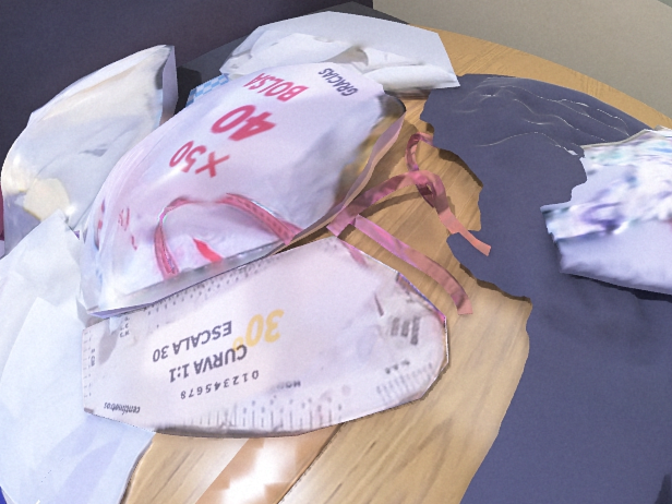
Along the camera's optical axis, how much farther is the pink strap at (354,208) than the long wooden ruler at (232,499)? The pink strap at (354,208) sits 0.150 meters further back.
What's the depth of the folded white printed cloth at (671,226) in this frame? The folded white printed cloth at (671,226) sits about 0.198 meters away.
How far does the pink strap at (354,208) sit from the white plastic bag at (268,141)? Roughly 0.116 meters.
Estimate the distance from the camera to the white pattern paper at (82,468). The camera is 0.202 meters from the white pattern paper at (82,468).
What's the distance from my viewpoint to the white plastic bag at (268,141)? I'd estimate 0.335 meters.
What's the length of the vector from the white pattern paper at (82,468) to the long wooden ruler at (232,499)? Around 0.161 meters, point to point.
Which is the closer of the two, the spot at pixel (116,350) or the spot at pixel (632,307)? The spot at pixel (632,307) is closer to the camera.
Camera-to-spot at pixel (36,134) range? About 0.299 meters.
